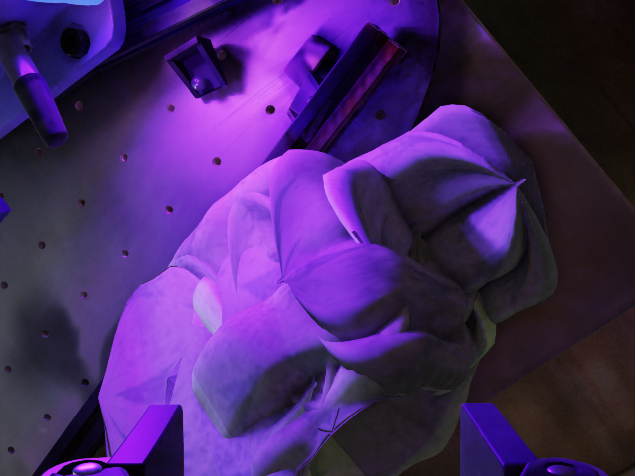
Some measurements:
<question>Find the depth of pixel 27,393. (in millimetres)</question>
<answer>457mm</answer>
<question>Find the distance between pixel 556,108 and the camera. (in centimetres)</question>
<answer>103cm</answer>
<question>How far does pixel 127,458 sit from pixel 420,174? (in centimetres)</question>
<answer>21cm</answer>
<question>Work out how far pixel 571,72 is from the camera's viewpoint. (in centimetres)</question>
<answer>102cm</answer>
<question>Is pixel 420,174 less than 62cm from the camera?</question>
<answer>yes</answer>
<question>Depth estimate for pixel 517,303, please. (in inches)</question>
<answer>12in</answer>
